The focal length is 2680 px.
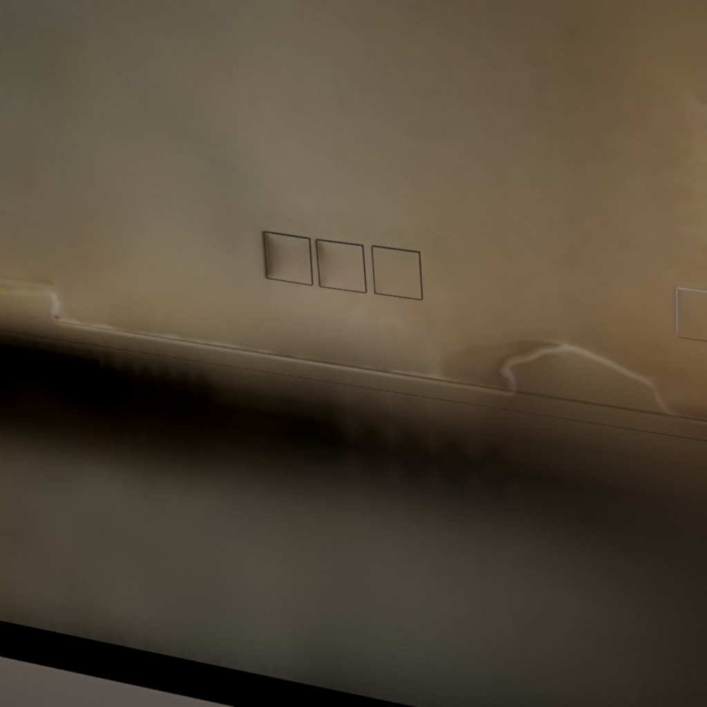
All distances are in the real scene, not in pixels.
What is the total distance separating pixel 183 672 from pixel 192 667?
2.7 centimetres

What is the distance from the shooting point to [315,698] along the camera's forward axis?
4.938 metres

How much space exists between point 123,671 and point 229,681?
0.232 meters

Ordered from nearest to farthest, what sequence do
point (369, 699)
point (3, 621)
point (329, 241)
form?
1. point (329, 241)
2. point (369, 699)
3. point (3, 621)

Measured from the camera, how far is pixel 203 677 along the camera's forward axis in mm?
5036

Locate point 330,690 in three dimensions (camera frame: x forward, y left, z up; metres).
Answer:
(4.914, 0.042, -0.619)

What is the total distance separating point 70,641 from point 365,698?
626 millimetres

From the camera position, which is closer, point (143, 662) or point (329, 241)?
point (329, 241)

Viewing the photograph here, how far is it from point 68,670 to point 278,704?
457 mm

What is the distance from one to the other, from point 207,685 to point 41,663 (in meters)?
0.371

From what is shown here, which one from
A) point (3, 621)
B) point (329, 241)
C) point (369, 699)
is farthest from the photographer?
point (3, 621)

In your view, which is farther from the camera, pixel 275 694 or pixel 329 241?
pixel 275 694

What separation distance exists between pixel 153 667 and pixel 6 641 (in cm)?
32.9

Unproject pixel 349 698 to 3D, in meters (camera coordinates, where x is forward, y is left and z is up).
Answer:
(4.903, 0.008, -0.632)

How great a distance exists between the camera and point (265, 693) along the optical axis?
4986mm

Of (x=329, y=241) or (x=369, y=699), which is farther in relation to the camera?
(x=369, y=699)

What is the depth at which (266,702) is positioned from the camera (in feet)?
16.390

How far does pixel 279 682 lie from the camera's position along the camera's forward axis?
4.959m

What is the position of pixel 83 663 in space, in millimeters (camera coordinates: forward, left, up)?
(5154, 519, -596)

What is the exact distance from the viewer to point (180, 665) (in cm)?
504.8

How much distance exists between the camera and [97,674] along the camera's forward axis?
5.152m

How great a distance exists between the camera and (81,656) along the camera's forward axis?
5148 mm

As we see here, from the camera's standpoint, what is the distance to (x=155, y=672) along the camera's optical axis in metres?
5.084
